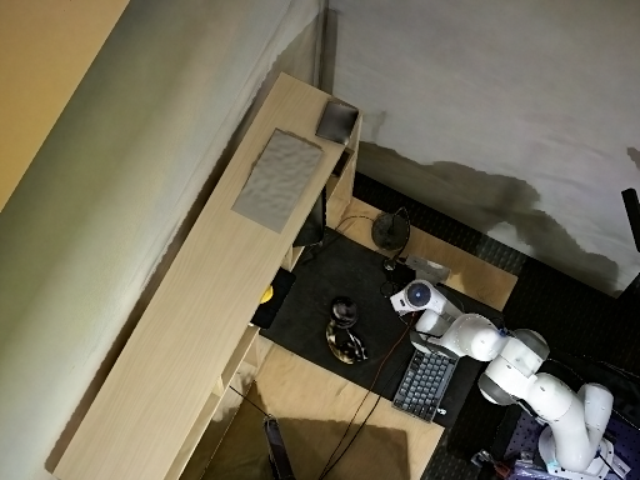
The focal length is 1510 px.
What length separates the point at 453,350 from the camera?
4160mm

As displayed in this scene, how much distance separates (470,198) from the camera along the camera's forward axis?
207.05 inches

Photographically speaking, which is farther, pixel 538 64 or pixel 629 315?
pixel 629 315

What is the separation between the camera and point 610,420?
15.072 ft

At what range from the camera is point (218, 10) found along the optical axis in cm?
324.2

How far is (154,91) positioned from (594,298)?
2792 millimetres

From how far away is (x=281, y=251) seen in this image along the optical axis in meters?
3.904

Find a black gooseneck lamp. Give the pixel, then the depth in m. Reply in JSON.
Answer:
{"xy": [390, 229], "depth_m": 4.657}

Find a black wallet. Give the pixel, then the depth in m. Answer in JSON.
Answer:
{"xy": [340, 133], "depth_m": 3.984}

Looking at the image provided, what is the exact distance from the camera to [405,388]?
4545 mm

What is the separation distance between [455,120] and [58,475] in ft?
5.687

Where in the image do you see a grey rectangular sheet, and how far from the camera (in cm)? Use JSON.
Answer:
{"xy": [271, 181], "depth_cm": 394.5}

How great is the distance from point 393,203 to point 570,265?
2.239 ft

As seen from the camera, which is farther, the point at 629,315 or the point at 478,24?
the point at 629,315

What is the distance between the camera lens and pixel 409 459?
452.6 cm

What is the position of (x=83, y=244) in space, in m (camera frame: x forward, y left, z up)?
(3.111, 0.487, -0.009)

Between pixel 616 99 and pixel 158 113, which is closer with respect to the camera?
pixel 158 113

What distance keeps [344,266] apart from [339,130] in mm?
788

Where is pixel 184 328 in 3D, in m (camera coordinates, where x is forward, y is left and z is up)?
(3.840, 0.344, -0.224)

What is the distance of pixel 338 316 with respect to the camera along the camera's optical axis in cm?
460.4
